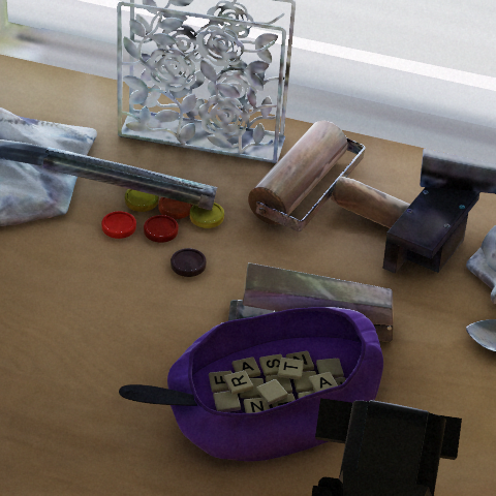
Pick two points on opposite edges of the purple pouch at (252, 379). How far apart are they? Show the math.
True span: about 11.9 cm
Edges: (240, 319), (268, 459)
Apparent span = sqrt((268 - 240)^2 + (459 - 319)^2) = 143 px
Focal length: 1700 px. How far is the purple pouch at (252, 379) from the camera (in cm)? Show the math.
Depth = focal length * true span / apparent span = 1700 * 11.9 / 143 = 141.5 cm
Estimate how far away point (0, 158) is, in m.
1.537
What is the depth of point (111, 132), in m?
1.612
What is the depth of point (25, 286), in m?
1.459
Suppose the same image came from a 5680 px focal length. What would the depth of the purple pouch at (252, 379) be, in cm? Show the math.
Depth = focal length * true span / apparent span = 5680 * 11.9 / 143 = 472.7 cm
